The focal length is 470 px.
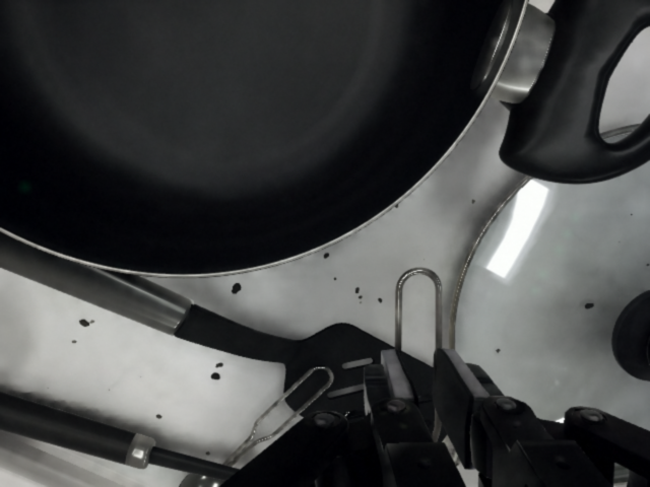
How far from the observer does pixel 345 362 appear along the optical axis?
300 millimetres

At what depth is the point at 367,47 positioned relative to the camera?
0.259 meters

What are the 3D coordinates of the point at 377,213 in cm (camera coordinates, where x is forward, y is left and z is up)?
(17.6, -1.9, 1.1)

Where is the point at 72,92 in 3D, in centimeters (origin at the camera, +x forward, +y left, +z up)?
(25.0, 13.4, 8.0)

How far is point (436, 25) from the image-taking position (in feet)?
0.794

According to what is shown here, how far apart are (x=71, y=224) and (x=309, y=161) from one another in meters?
0.126

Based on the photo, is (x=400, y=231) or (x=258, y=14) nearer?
(x=258, y=14)

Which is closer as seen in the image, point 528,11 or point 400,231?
point 528,11

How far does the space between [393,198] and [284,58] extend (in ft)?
0.405

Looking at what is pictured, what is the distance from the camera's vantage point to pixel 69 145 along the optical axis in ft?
0.814

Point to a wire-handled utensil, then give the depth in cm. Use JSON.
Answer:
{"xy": [439, 315], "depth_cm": 15.9}

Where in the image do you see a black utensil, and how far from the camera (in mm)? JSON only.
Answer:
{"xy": [37, 427], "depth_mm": 269}

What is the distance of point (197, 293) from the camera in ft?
0.932

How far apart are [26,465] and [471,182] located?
31.5 cm

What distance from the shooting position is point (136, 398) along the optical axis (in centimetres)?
29.5

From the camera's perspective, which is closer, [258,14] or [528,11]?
[528,11]

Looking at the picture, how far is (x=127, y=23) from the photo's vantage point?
24.5 centimetres

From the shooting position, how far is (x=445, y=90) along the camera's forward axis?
21.4 centimetres

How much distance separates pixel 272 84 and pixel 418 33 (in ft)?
0.272
